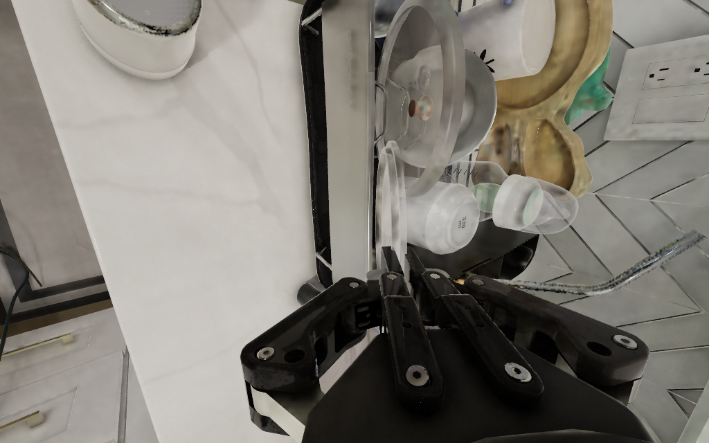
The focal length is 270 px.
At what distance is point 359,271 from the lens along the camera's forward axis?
0.253 metres

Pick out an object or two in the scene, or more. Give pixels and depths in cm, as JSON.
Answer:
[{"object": "dish rack", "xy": [356, 258], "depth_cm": 25.3}, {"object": "clear round dish", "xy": [394, 187], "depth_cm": 16.5}, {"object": "long thin tube", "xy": [628, 273], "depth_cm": 18.3}]

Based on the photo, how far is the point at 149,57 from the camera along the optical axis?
0.565 feet

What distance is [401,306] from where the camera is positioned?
9.3 centimetres

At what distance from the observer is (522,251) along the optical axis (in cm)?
39.4

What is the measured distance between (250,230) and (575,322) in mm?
283

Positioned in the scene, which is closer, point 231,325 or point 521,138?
point 231,325

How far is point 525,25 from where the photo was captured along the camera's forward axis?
262mm

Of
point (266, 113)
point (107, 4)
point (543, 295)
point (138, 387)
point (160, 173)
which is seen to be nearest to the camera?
point (107, 4)

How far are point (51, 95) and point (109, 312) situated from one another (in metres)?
0.951

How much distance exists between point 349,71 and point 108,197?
222 mm

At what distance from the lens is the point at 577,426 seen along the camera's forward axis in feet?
0.201

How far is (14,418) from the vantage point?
0.527m

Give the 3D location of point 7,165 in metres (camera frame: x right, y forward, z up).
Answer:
(-0.978, 0.751, 0.159)

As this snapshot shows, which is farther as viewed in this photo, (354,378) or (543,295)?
(543,295)

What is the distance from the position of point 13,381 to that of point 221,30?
92.9cm

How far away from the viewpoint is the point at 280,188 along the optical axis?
1.010 feet

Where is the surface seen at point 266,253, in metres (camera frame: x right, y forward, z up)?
(-0.105, 0.316, -0.038)
